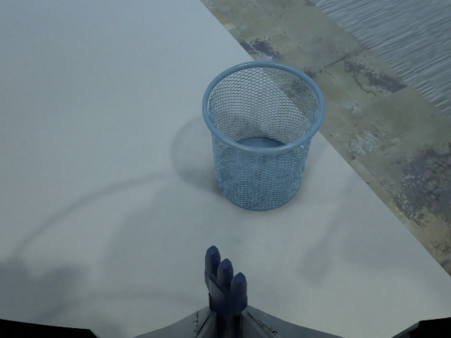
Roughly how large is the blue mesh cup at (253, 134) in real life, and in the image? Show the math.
Actual span ≈ 12.2 cm
Opposite edges: (230, 202), (278, 62)
Span in the image = sqrt((278 - 230)^2 + (202 - 62)^2) = 148 px
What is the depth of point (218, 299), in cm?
8.0
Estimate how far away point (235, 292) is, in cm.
7.2
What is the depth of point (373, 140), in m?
1.679
